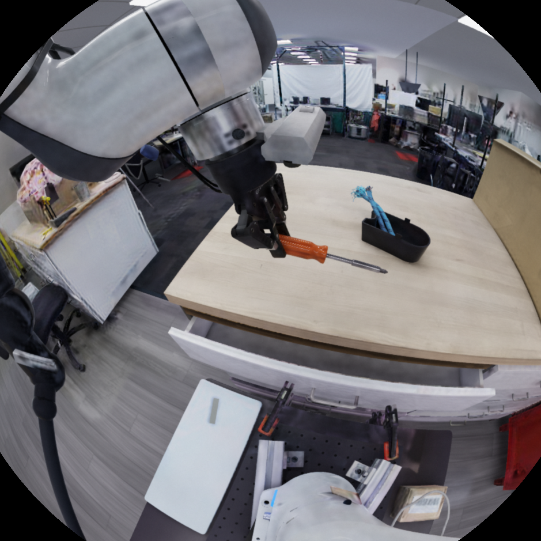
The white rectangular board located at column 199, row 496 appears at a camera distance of 25.8 centimeters.
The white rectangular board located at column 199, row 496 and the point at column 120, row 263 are 164.6 centimeters apart.
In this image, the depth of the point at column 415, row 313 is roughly 37.8 centimeters.
